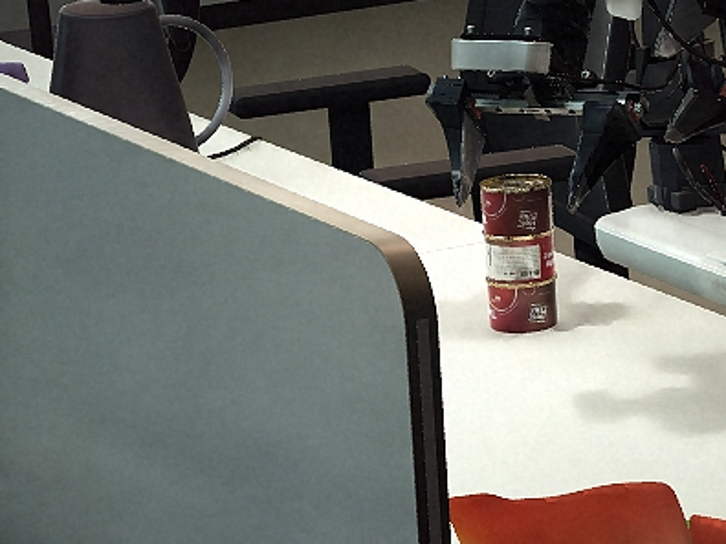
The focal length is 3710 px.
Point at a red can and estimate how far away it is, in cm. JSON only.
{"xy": [508, 217], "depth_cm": 276.0}
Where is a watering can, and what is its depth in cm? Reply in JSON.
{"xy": [140, 79], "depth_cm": 330.1}
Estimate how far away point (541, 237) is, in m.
2.768
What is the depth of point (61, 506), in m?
2.037
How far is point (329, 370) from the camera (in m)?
1.670
